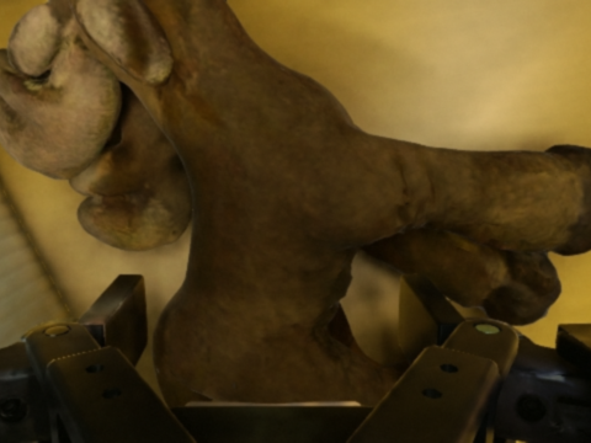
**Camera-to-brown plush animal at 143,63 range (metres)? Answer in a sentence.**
I'd estimate 0.128 meters.

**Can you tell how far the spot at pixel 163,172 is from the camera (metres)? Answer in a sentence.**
That's 0.172 meters.

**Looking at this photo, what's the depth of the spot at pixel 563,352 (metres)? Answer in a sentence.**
I'd estimate 0.104 meters.

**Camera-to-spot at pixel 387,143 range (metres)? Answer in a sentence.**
The camera is 0.140 meters from the spot at pixel 387,143.

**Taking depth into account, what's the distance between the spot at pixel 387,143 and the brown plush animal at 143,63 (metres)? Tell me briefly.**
Close to 0.065 meters.

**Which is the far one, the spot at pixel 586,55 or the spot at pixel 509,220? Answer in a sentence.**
The spot at pixel 586,55 is farther.

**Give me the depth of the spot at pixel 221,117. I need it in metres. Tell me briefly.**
Around 0.134 meters.

